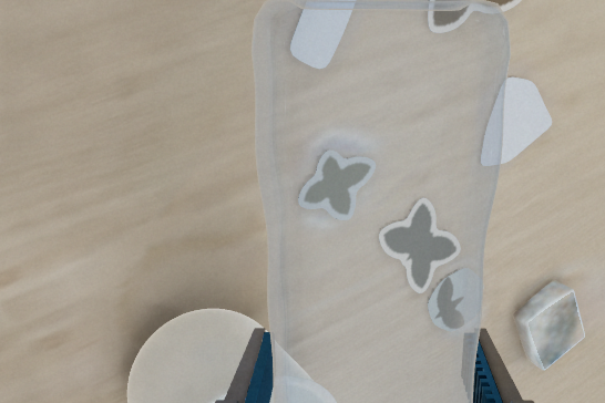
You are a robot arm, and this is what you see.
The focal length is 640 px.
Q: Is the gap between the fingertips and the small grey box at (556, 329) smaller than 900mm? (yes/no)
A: Yes.
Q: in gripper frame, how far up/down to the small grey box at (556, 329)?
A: Down by 145mm.
